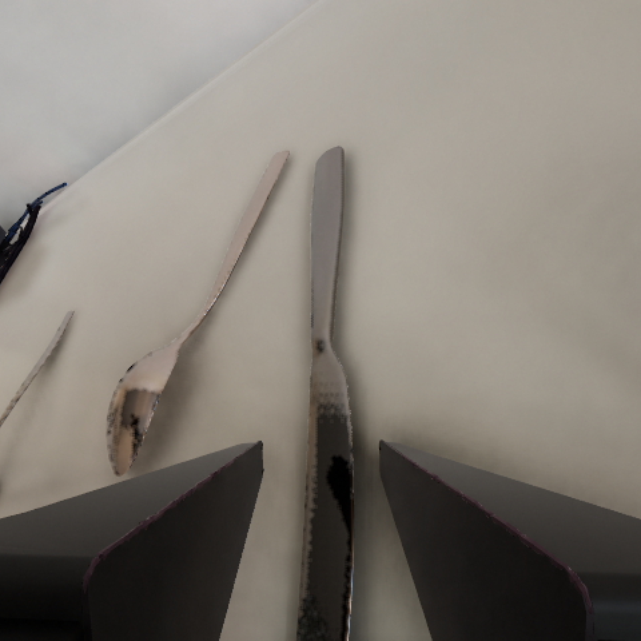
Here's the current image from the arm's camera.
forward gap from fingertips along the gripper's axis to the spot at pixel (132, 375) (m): 0.05
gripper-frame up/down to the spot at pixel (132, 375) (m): up: 0.01
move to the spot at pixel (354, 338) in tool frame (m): right: 0.01 / up: 0.03 / forward: 0.03
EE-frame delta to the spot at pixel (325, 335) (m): right: 0.00 / up: 0.04 / forward: 0.03
